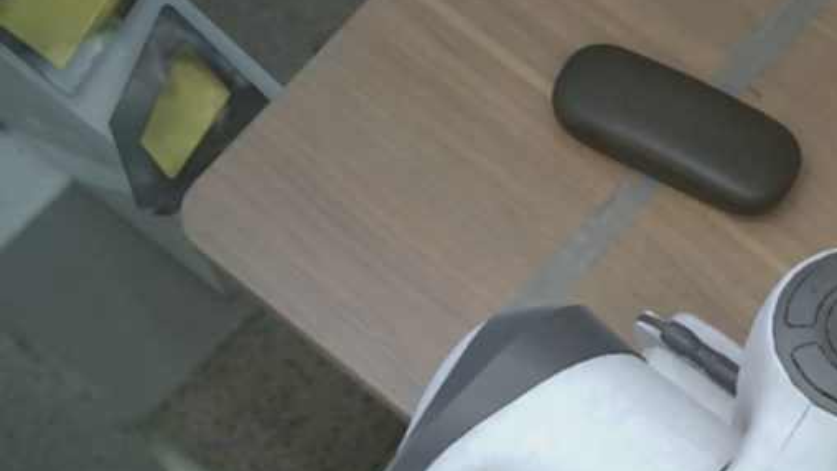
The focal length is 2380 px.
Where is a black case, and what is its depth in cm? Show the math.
Location: (740, 147)
Edge pixels: (558, 72), (793, 186)
Apparent size = sqrt((793 - 558)^2 + (186 - 72)^2) = 261 px
Physical size ≈ 16.4 cm
Distance = focal length * physical size / apparent size = 2380 * 16.4 / 261 = 149.5 cm
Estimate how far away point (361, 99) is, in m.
1.518
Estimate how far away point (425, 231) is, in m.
1.487
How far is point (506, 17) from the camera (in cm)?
153.6
